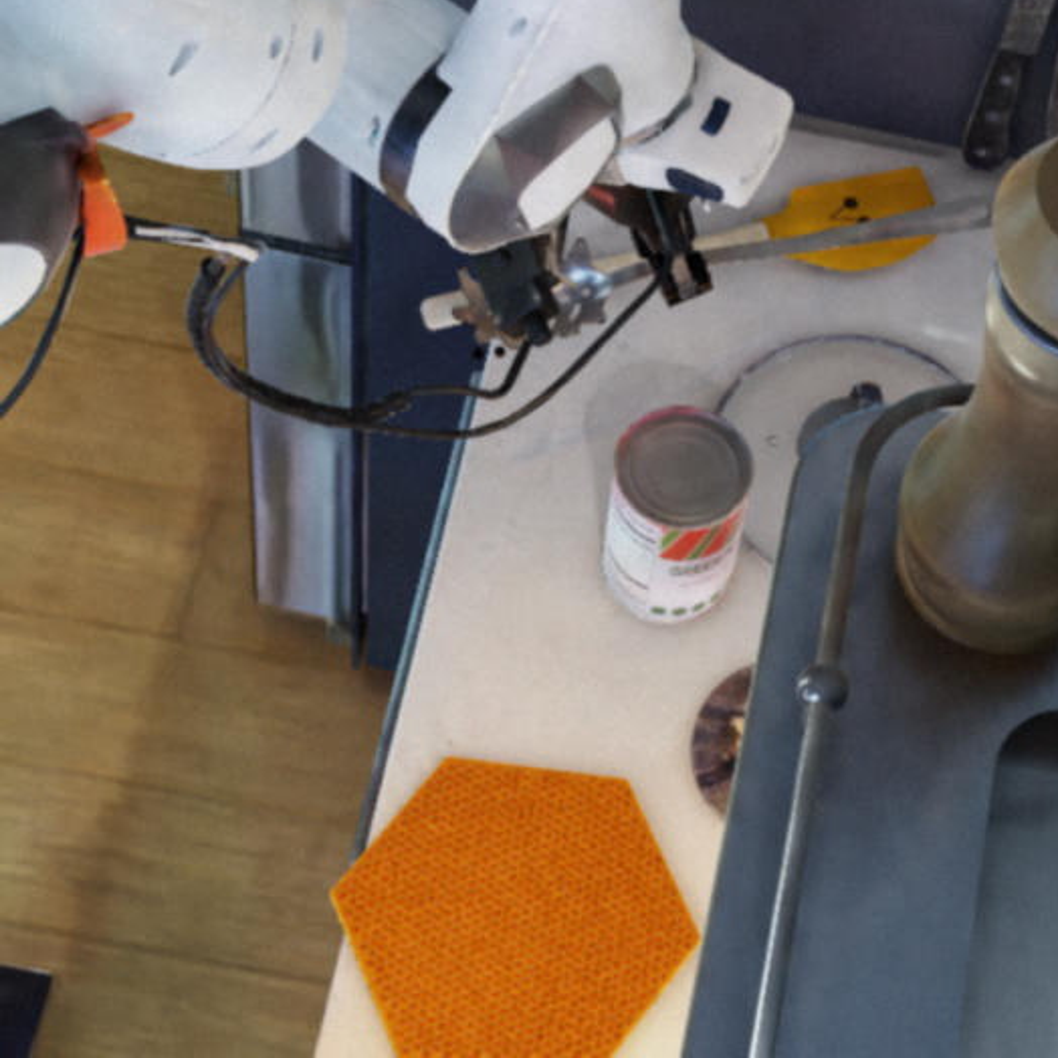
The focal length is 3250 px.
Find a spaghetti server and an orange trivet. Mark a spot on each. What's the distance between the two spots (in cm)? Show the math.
Spaghetti server: pixel (939, 219), depth ≈ 190.2 cm
Orange trivet: pixel (554, 857), depth ≈ 171.8 cm
Offset in the image plane ≈ 40.2 cm
Depth offset = 190.2 − 171.8 = 18.4 cm
Distance = √(offset in the image plane² + depth offset²) = √(40.2² + 18.4²) = 44.2 cm
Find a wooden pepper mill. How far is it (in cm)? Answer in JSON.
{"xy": [1032, 429], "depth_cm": 82.6}
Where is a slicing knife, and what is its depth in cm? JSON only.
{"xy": [1036, 7], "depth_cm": 185.3}
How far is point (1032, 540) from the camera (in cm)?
86.8
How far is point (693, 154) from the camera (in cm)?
163.4
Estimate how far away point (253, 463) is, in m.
2.514
